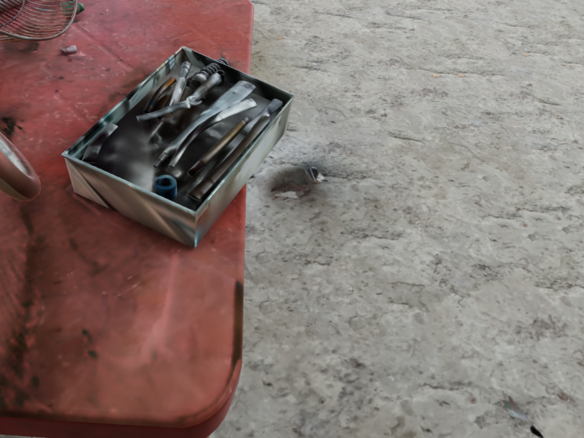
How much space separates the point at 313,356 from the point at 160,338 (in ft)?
2.511

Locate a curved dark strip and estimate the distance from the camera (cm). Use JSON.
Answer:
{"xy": [92, 151], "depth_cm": 45.9}

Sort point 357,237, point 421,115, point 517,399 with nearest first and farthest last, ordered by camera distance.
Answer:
point 517,399 < point 357,237 < point 421,115

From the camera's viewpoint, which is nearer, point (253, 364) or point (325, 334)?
point (253, 364)

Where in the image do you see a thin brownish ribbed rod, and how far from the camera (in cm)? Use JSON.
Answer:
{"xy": [212, 152], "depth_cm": 46.9}

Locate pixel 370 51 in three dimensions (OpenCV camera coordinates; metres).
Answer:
(0.319, -0.688, 2.086)

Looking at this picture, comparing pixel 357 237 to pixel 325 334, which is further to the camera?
pixel 357 237

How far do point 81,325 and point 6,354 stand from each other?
0.056 m

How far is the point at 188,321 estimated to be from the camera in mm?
403

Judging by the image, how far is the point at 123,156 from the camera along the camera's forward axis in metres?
0.473

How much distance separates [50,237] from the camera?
43.6cm

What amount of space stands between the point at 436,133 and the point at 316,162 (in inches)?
18.95

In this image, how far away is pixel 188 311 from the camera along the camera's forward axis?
40.9 cm

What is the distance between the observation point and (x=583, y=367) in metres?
1.209

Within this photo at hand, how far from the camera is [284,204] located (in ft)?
4.620

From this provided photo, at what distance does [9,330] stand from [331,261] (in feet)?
3.214

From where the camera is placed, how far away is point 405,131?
174.1 centimetres

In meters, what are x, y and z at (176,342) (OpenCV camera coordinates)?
(-0.091, 0.098, 0.389)

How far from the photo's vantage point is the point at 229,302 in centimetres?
42.2
